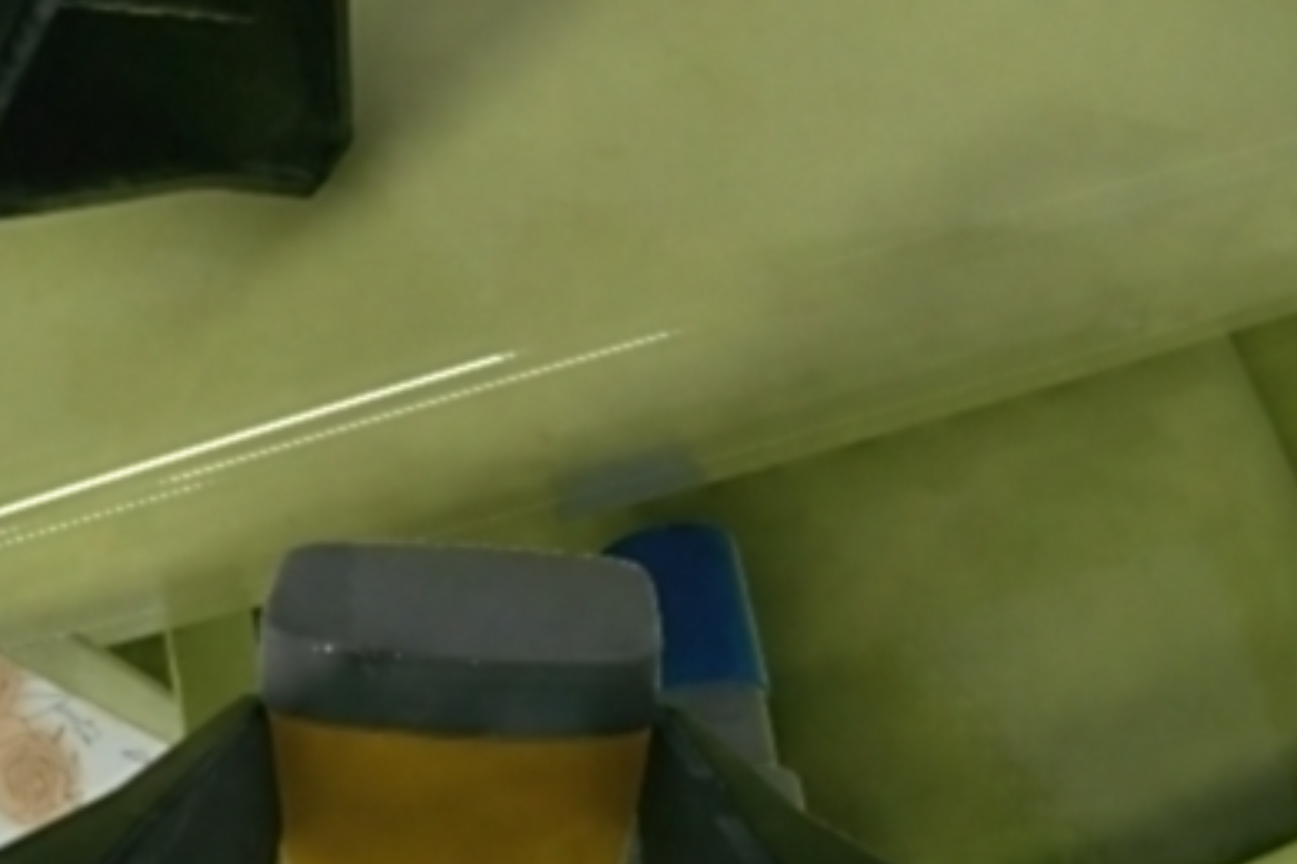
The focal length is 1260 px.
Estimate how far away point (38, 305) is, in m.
0.175
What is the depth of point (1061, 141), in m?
0.161
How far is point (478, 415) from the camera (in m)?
0.163
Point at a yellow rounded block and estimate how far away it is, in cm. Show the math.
Position in the image: (365, 792)
Edge pixels: (283, 826), (626, 844)
Span in the image = sqrt((626 - 283)**2 + (844 - 826)**2) = 343 px
Actual span ~ 4.1 cm
Depth = focal length * actual span / span in the image = 1260 * 4.1 / 343 = 15.1 cm
